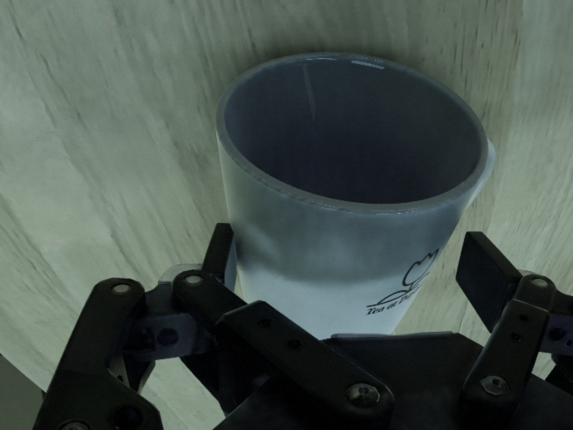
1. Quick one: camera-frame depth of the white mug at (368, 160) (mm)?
185
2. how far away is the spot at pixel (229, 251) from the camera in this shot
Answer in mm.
134
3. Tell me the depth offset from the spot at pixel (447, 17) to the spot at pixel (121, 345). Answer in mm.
-61
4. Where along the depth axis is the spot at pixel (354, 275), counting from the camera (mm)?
121
